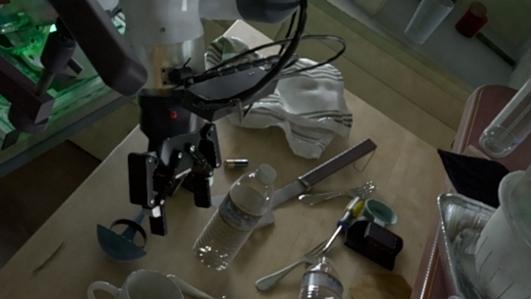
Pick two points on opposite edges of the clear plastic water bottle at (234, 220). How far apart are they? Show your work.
Real size ≈ 6.2 cm
Opposite edges: (217, 209), (251, 232)
Apparent size = √((251 − 217)² + (232 − 209)²) = 41 px
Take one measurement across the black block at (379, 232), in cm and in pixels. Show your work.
Real size ≈ 10.2 cm
Opposite edges: (355, 219), (403, 246)
Apparent size = √((403 − 355)² + (246 − 219)²) = 55 px
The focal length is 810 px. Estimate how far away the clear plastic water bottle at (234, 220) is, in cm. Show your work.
Depth = focal length × real size / apparent size = 810 × 6.2 / 41 = 122.5 cm
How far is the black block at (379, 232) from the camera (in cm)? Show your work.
Depth = focal length × real size / apparent size = 810 × 10.2 / 55 = 150.2 cm
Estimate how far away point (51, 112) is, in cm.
142.5
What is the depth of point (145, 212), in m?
0.923
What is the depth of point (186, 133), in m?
0.901
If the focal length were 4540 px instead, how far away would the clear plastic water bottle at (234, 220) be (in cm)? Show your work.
Depth = focal length × real size / apparent size = 4540 × 6.2 / 41 = 686.5 cm
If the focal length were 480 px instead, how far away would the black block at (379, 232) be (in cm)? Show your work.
Depth = focal length × real size / apparent size = 480 × 10.2 / 55 = 89.0 cm
